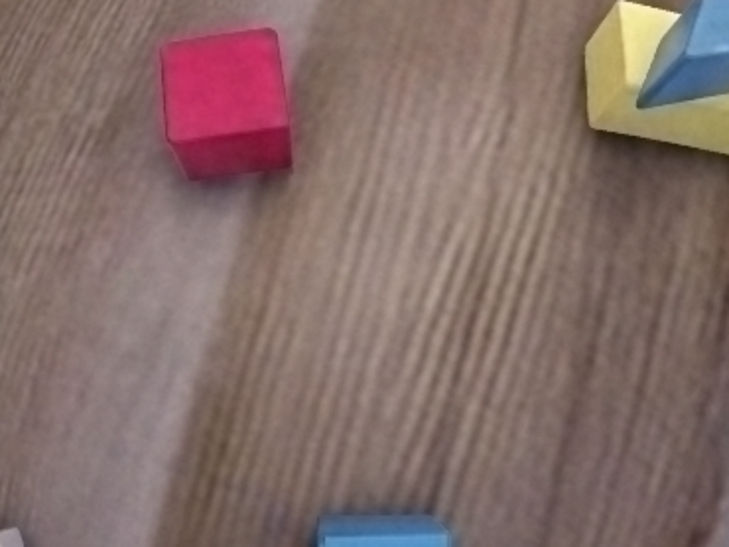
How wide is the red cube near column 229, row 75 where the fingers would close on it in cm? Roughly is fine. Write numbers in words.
three centimetres
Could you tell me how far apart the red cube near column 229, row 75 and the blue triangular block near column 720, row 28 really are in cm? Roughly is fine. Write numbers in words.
twelve centimetres
